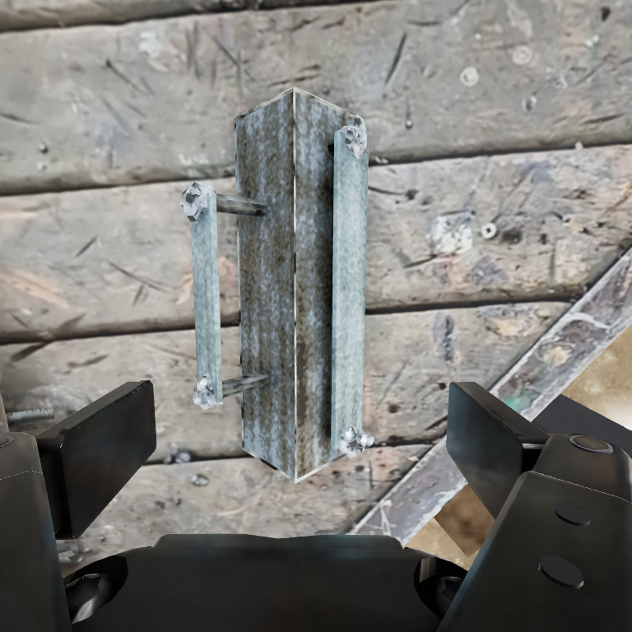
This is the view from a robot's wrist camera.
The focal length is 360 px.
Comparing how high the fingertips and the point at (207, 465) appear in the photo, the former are higher.
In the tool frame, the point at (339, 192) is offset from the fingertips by 1.5 centimeters to the right, 7.5 centimeters up and 4.8 centimeters forward.
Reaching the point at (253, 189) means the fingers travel 2.6 centimeters to the left, 8.1 centimeters up and 6.8 centimeters forward.
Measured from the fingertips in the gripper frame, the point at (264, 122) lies 1.9 centimeters to the left, 10.9 centimeters up and 6.2 centimeters forward.
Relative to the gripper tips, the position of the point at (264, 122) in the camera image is higher.
